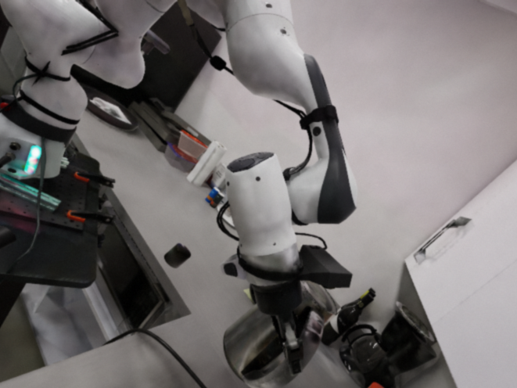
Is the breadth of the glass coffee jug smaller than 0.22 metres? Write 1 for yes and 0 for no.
1

